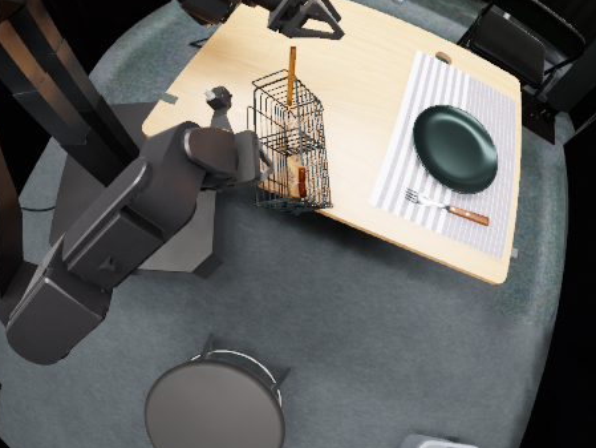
> Based on this photo, what's the distance between the stool at (x=205, y=402) and the fork at (x=462, y=213), in millimetres?
683 millimeters
> Based on this photo, what's the distance between the spot at pixel (x=380, y=216) and the black wire utensil basket at (x=325, y=205), in millimetres?
118 millimeters
> Based on this photo, what's the distance between the dark round dish at (x=473, y=162) and the spot at pixel (x=396, y=204), in millimetres?
211 millimeters
> Based on this photo, what's the distance between the folding chair at (x=531, y=57) and the spot at pixel (x=177, y=439), in millimetres?
1910 millimeters
> Based on this photo, what's the distance between the spot at pixel (x=434, y=380) and the spot at pixel (x=384, y=298), in millimetres?
405 millimeters
